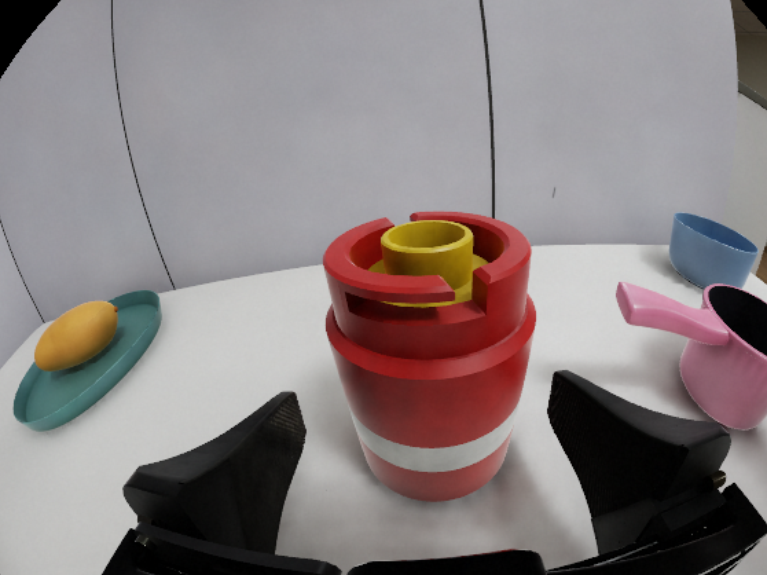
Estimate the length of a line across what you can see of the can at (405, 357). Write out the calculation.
Real size ~ 5.7 cm
Edges: (334, 360), (530, 352)
Size in the image = sqrt((530 - 334)**2 + (360 - 352)**2) = 196 px
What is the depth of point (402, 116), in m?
0.264
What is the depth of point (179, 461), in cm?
6.5
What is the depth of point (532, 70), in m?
0.232
